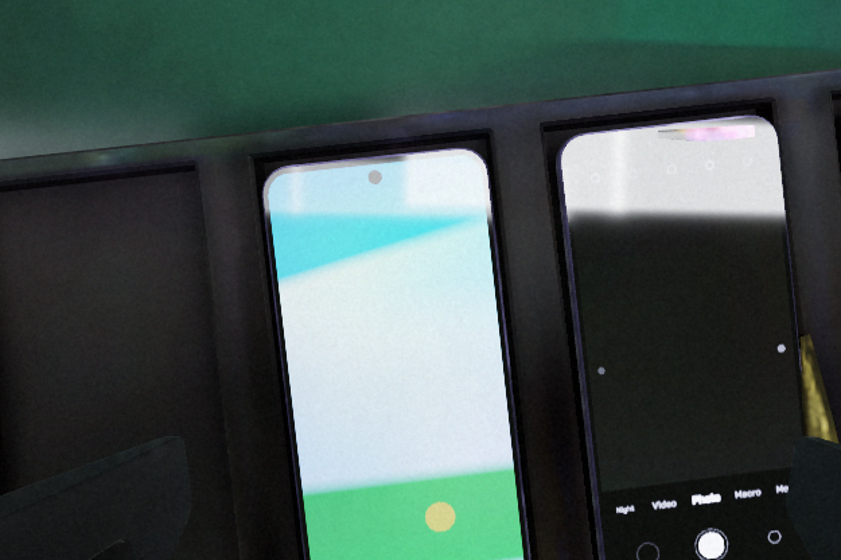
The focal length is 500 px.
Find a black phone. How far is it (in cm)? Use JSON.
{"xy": [696, 191], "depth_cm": 16.7}
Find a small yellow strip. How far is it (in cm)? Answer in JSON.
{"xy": [812, 405], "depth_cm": 16.9}
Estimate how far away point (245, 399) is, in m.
0.17
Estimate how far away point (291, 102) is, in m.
0.19
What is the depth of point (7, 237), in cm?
17.2
